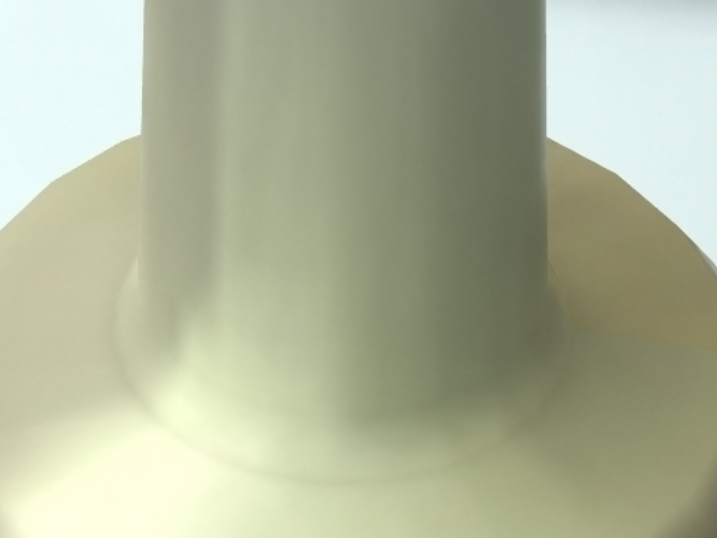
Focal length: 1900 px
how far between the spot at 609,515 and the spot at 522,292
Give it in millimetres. About 7 millimetres.
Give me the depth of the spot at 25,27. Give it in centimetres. About 30.9 centimetres.
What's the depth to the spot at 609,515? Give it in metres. About 0.058 metres.
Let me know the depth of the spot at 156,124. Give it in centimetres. About 5.6 centimetres.
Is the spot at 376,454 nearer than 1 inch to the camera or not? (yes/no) No.
